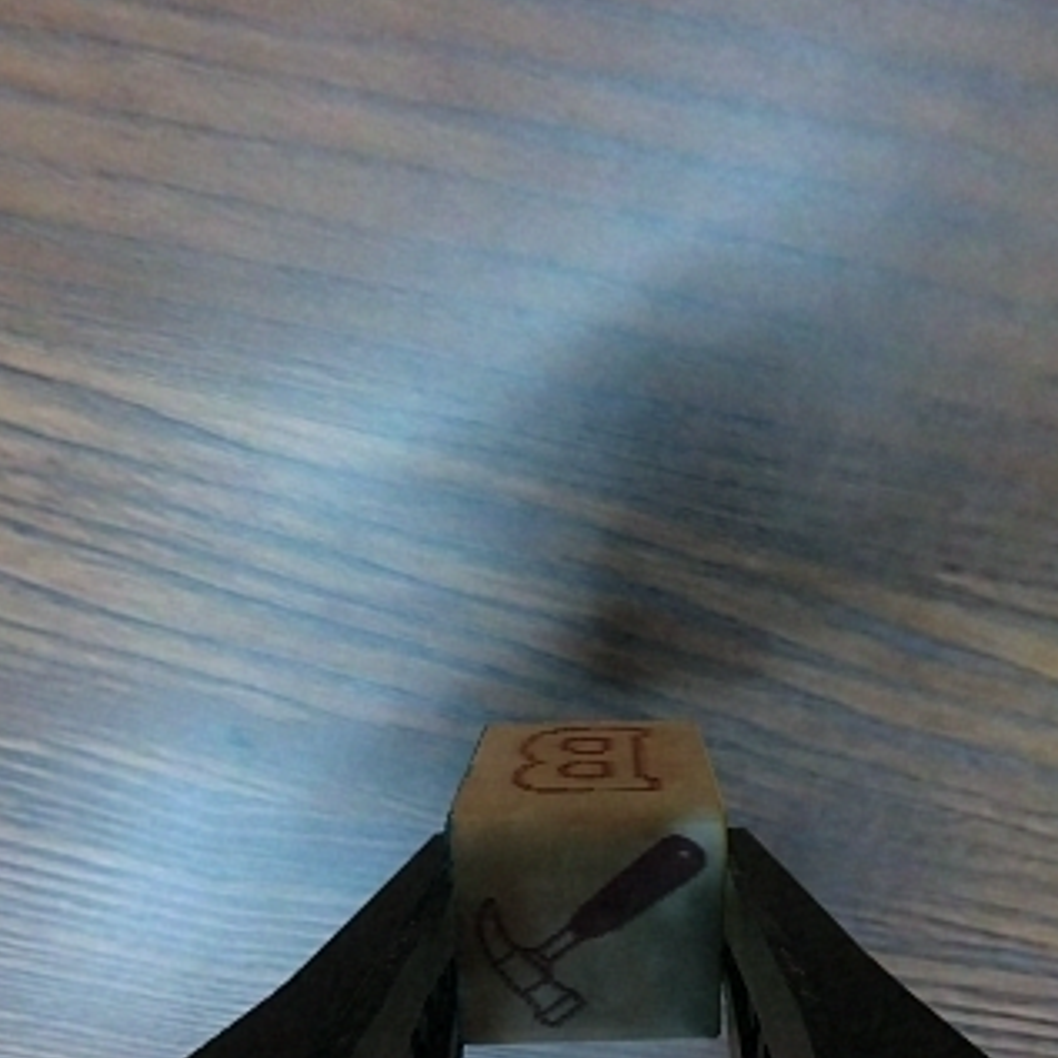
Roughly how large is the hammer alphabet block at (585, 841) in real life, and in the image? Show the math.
Physical size: about 3.9 cm
Edges: (585, 720), (585, 1040)
Apparent size = 1040 - 720 = 320 px
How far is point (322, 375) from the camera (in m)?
0.13
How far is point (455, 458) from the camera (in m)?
0.13
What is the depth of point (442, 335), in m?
0.12
